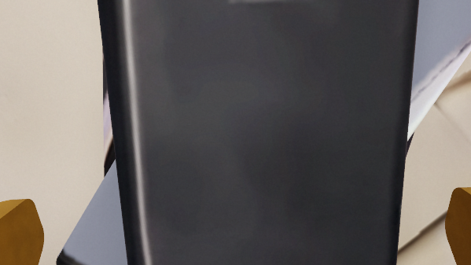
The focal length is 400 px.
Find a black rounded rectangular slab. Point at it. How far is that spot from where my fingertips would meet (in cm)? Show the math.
Where the fingertips would meet: pixel (242, 206), depth ~ 9.5 cm
Black rounded rectangular slab: pixel (239, 49), depth ~ 9.0 cm
Ahead = object depth - fingertip depth = 9.0 - 9.5 = -0.5 cm
Right of the fingertips ~ -0.1 cm
Down from the fingertips ~ -3.7 cm
Distance = sqrt(ahead**2 + right**2 + down**2) = sqrt((-0.5)**2 + (-0.1)**2 + (-3.7)**2) = 3.7 cm
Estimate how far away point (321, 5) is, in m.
0.087
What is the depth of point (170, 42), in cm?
9.0
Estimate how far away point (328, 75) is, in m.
0.091
